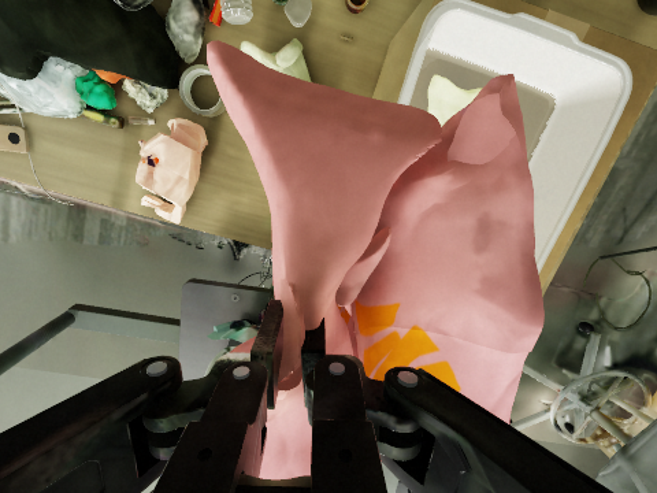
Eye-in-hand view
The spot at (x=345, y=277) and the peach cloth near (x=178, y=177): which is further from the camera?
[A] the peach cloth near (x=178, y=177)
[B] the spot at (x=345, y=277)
[A] the peach cloth near (x=178, y=177)
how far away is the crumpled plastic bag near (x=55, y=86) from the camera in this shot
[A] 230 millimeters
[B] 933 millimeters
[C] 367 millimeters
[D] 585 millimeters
[D] 585 millimeters
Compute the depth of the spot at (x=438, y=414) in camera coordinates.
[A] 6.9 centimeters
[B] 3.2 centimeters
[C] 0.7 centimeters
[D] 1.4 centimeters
[A] 6.9 centimeters
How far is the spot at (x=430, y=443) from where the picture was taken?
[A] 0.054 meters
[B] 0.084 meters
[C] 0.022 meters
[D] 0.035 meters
[B] 0.084 meters
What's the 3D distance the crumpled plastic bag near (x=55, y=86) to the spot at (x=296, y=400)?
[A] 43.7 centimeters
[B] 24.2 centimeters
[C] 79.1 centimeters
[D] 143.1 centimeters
[C] 79.1 centimeters
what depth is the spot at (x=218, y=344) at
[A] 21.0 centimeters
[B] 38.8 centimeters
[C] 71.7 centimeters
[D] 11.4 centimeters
[C] 71.7 centimeters
